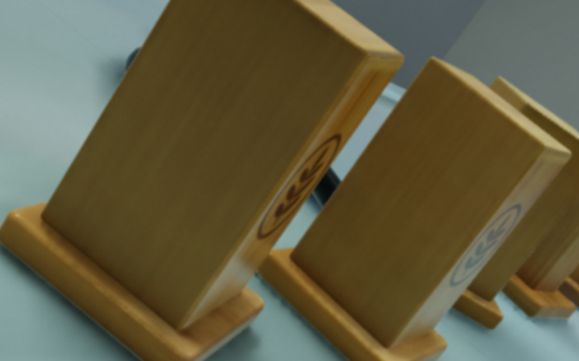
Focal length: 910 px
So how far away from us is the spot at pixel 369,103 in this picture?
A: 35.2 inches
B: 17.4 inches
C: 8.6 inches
C
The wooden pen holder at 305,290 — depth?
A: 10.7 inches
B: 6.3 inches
A
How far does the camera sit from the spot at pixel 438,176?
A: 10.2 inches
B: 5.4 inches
A
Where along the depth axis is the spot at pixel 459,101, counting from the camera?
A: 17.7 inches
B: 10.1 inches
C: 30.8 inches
B
